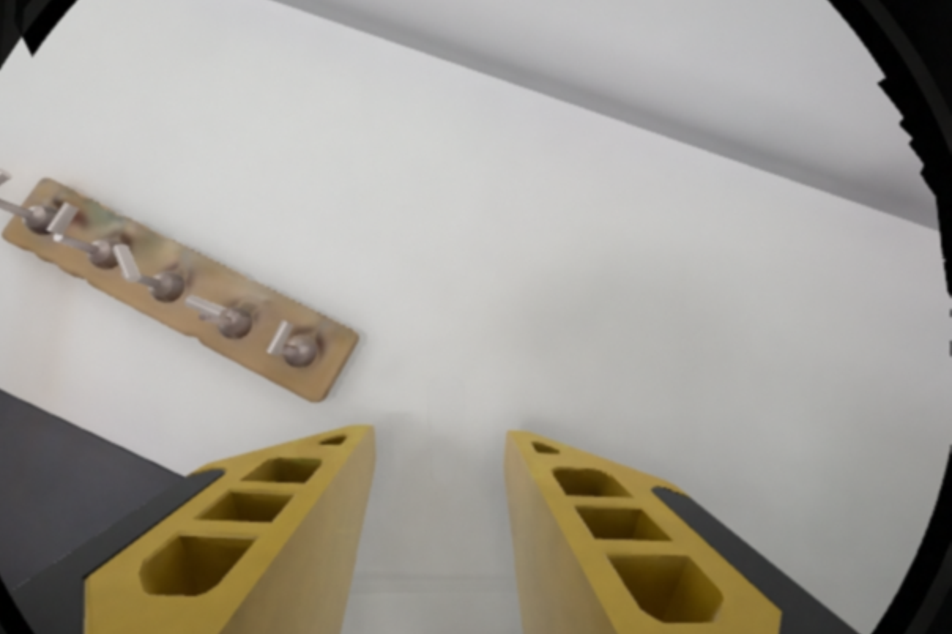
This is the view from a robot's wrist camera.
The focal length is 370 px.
In the gripper's forward direction, the gap from the tips to the wooden strip at (249, 316) measures 2.4 cm.
For the tool tip to get to the spot at (107, 231), move it 10.5 cm left, 4.7 cm up and 3.8 cm forward.
Using the gripper's own axes, the move from the fingertips to the spot at (78, 259) is 11.2 cm left, 3.9 cm up and 3.3 cm forward.
Relative to where the gripper currently aims, the wooden strip at (249, 316) lies 5.7 cm left and 2.5 cm up.
